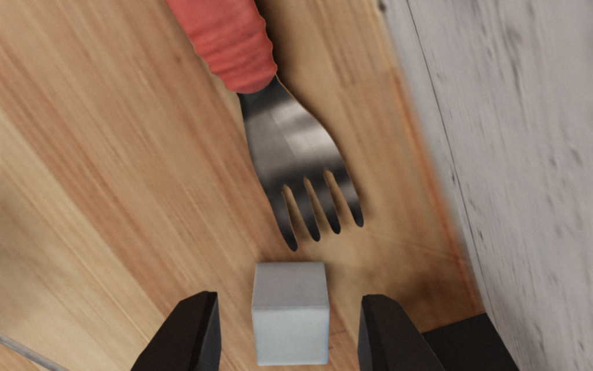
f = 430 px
In the tool frame, the spot at pixel column 308, row 114 is offset from the fingertips by 6 mm right, 67 mm up and 10 mm forward.
From the fingertips, the distance to the spot at pixel column 134, row 298 comes to 58 mm.
The gap between the jaw tips and the spot at pixel column 163, row 316 is about 51 mm.
